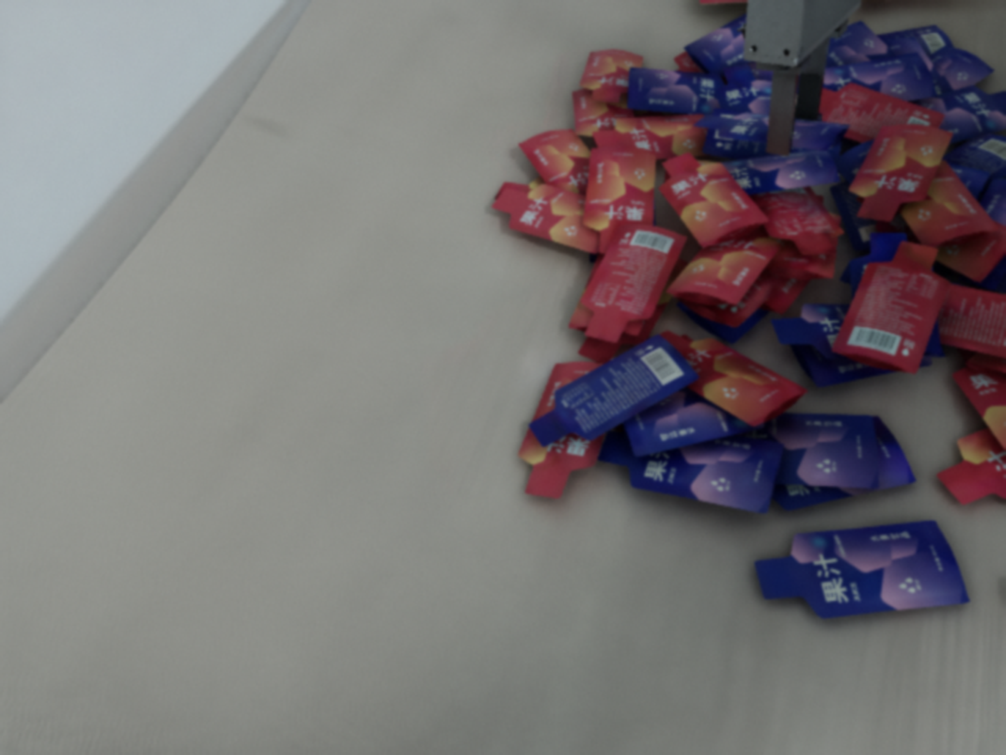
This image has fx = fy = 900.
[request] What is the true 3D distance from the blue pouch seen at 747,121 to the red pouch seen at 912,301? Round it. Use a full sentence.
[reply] The actual distance between the blue pouch seen at 747,121 and the red pouch seen at 912,301 is close to 24 cm.
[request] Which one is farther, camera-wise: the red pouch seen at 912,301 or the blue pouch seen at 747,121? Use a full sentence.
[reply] Of the pair the red pouch seen at 912,301 and the blue pouch seen at 747,121, the one farther out is the blue pouch.
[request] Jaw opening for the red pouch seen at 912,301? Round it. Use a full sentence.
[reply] The red pouch seen at 912,301 has a width of 7 cm.
